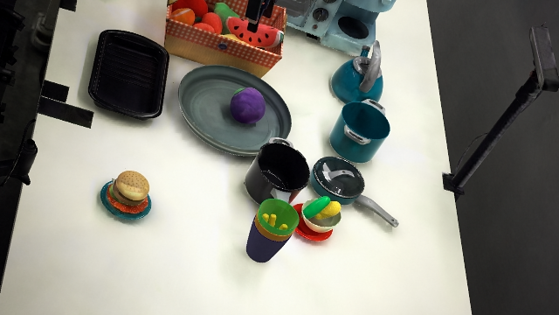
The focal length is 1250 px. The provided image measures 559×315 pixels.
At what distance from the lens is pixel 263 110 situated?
2.620 metres

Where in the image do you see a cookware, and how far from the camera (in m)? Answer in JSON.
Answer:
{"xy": [351, 185], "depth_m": 2.577}

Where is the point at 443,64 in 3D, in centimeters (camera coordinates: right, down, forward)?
(53.1, -30.2, 407.0)

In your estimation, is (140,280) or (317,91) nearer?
(140,280)

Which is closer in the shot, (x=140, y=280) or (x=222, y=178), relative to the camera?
(x=140, y=280)

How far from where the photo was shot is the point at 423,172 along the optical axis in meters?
2.756

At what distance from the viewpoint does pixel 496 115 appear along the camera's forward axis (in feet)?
12.193

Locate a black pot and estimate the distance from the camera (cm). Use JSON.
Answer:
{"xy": [285, 168], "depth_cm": 254.1}

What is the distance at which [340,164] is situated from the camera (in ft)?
8.563

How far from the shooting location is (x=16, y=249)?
2.185 metres

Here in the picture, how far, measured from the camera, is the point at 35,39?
147.11 inches

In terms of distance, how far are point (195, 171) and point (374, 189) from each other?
0.406 metres

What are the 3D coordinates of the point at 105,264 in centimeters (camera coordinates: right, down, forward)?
(-31.1, 19.1, 223.7)

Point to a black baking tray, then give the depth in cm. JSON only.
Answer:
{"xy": [136, 72], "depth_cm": 262.6}

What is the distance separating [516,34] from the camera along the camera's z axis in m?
3.682

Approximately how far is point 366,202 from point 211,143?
34.1 centimetres

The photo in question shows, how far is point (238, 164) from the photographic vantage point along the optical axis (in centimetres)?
255.2

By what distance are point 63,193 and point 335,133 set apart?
2.106ft

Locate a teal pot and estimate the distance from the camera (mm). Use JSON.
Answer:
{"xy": [348, 135], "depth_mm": 2619}

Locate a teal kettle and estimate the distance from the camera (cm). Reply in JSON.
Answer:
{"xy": [358, 85], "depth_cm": 279.4}

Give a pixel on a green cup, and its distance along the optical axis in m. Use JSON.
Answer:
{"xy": [292, 216], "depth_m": 2.353}

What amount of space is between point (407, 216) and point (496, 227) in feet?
3.203

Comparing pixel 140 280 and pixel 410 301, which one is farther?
pixel 410 301
